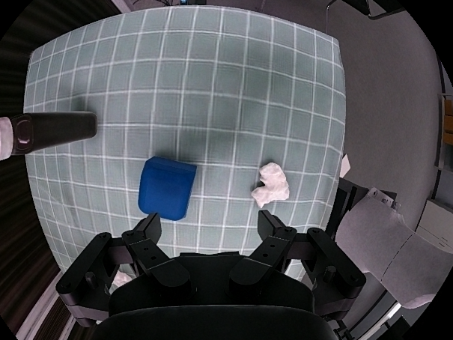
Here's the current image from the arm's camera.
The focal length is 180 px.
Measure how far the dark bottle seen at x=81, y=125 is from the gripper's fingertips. 19.9 cm.
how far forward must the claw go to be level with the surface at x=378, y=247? 0.9 cm.
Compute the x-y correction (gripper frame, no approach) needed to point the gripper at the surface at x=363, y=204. Right by 30.2 cm, then down by 3.5 cm.
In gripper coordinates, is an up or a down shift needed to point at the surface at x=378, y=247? Down.
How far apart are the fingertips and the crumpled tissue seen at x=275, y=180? 12.4 cm.
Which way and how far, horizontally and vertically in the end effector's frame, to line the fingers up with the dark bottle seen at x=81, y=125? Left by 16.5 cm, then up by 9.9 cm.
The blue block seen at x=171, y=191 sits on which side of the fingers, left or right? Left.
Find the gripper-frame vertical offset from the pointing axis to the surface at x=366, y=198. Down by 2.5 cm.
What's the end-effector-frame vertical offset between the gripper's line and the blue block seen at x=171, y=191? Up by 1.5 cm.
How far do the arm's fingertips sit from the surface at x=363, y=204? 31.6 cm.
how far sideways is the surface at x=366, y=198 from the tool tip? Right by 31.5 cm.
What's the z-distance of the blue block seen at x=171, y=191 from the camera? 18.7 cm.
